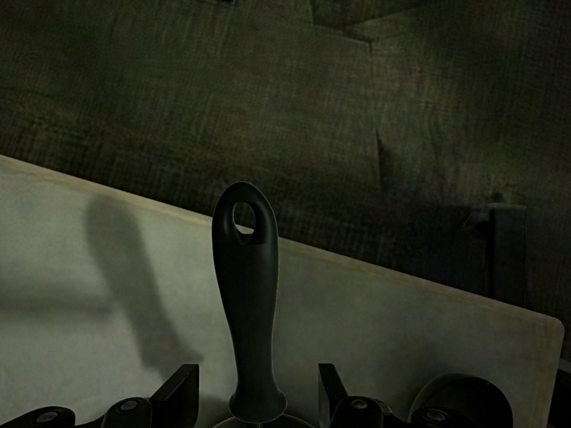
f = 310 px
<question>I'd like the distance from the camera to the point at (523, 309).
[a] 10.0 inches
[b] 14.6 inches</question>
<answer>a</answer>
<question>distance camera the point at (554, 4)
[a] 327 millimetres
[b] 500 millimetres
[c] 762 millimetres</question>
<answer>c</answer>
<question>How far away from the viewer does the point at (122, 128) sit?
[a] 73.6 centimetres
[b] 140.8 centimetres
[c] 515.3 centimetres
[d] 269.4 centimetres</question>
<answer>a</answer>
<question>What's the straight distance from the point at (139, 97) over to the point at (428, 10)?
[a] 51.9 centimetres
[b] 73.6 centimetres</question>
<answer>b</answer>
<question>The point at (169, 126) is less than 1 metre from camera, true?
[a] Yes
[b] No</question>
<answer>a</answer>
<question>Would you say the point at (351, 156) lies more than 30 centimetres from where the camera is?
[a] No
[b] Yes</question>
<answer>b</answer>
